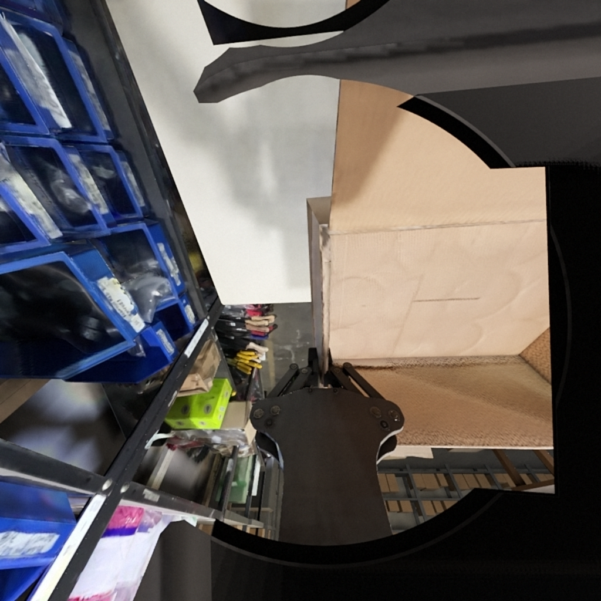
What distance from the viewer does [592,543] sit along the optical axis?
0.37 inches

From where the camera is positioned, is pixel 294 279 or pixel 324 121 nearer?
pixel 324 121

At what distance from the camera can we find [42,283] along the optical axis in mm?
311

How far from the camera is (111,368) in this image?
0.520m

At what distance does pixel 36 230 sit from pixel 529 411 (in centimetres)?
74.0

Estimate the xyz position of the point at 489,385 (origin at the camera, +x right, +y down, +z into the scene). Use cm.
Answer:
(28.8, 12.9, 27.4)

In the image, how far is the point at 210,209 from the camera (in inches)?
17.73

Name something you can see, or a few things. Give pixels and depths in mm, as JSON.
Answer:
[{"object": "large parts bin", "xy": [60, 363], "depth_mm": 347}]

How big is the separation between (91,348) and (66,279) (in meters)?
0.146

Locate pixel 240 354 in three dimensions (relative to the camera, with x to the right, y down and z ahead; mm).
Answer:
(-482, 434, 1451)

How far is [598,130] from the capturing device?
0.034 feet

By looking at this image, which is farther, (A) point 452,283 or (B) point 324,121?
(B) point 324,121

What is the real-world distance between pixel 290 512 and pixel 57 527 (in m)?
0.483

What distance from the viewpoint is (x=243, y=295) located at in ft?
2.005

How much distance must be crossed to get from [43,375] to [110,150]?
44.5cm

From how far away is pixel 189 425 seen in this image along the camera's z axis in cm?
86.9

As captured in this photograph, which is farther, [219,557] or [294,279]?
[294,279]

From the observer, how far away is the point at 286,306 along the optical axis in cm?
148.4
